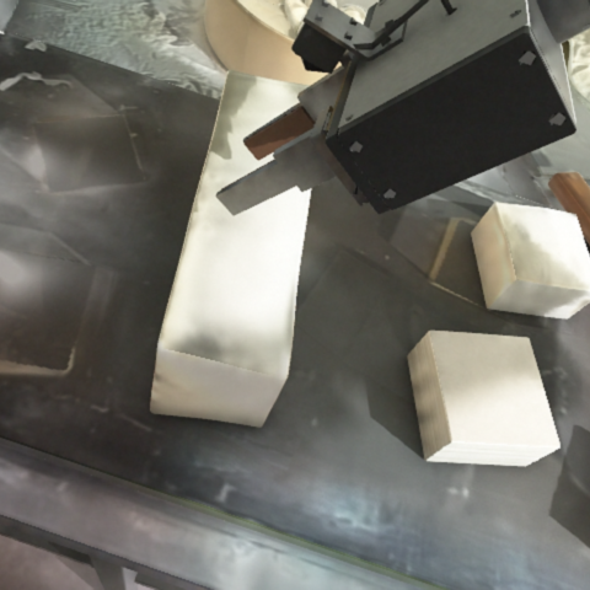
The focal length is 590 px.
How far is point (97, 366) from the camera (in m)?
0.40
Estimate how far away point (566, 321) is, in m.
0.48
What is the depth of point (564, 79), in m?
0.23
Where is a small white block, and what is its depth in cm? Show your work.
Location: (541, 242)
Endpoints: (530, 314), (543, 207)
Size in pixels = √((543 − 530)² + (314 − 207)²) = 108 px
Actual size ≈ 9.0 cm
Distance from the camera = focal length × actual size / size in pixels = 590 × 9.0 / 108 = 49.2 cm
